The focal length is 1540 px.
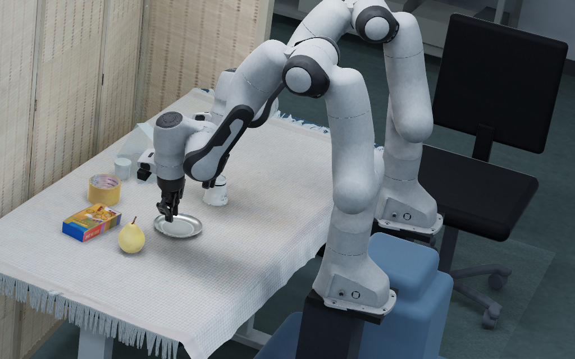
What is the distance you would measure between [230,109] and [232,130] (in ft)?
0.18

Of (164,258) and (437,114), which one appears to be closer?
(164,258)

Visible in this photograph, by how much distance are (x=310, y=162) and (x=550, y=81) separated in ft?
3.76

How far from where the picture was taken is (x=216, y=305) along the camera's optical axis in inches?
155.96

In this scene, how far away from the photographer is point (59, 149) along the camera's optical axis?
15.321ft

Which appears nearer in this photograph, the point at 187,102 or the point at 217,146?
the point at 217,146

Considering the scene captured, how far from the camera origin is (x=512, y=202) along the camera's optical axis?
5387mm

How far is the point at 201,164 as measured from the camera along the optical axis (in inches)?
155.01

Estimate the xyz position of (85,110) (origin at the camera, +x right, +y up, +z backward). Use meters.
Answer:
(-0.629, 0.214, -4.788)

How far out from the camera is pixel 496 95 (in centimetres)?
556.2

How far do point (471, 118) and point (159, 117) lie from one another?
6.277ft

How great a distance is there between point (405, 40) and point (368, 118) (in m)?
0.45

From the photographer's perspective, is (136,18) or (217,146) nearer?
(217,146)

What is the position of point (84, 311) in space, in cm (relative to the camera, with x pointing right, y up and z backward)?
(-51.4, -33.4, -389.5)

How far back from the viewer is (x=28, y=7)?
4180 millimetres

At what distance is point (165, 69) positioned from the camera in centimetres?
534.2

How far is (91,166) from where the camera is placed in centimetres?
455.1
